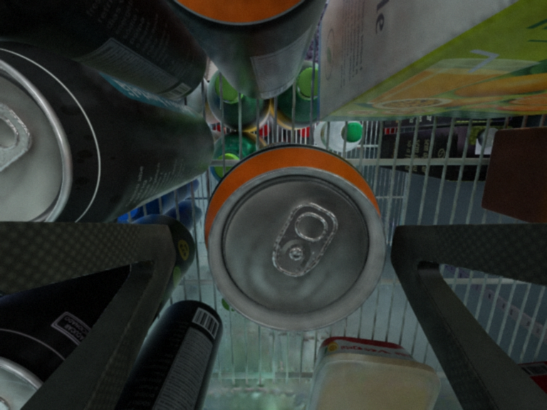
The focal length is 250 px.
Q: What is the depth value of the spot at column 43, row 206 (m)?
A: 0.08
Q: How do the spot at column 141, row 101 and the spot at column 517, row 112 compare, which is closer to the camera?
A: spot at column 141, row 101
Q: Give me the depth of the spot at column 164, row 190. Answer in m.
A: 0.14
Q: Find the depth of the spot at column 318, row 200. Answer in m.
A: 0.07
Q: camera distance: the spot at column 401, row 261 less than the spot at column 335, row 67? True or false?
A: True.
